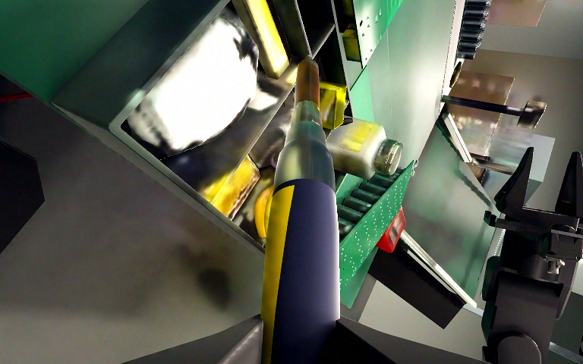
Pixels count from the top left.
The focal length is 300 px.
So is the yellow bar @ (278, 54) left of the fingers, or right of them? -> left
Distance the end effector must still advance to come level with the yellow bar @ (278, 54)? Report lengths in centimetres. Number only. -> 15.9
